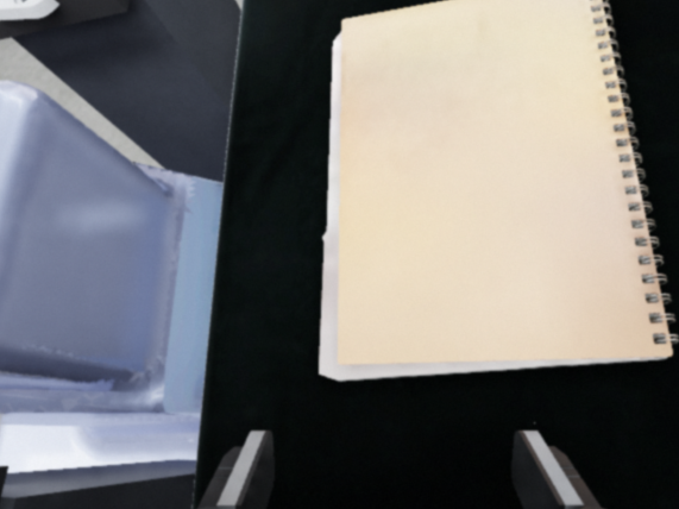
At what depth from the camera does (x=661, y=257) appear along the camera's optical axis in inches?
6.97

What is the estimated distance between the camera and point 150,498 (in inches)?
12.76

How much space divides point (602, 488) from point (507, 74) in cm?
20.2

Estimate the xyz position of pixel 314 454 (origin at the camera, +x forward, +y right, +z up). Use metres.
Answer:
(0.197, -0.011, -0.092)

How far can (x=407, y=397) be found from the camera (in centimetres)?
19.5

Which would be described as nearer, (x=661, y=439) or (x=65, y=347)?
(x=661, y=439)

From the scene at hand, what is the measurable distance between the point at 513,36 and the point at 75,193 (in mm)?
322

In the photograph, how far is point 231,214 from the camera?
0.864 feet

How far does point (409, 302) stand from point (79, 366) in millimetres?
272

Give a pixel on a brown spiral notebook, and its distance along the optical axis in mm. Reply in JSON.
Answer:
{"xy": [469, 120], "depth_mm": 230}

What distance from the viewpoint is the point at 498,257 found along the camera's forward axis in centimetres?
19.8

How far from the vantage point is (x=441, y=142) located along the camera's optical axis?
9.05 inches

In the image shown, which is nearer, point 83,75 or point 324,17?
point 324,17

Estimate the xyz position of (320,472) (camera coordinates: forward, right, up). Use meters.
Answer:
(0.193, -0.008, -0.099)

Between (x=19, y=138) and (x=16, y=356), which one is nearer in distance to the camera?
(x=16, y=356)

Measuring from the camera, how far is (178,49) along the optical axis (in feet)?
1.382

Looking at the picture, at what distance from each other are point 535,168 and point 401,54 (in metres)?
0.107

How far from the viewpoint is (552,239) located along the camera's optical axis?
193 millimetres
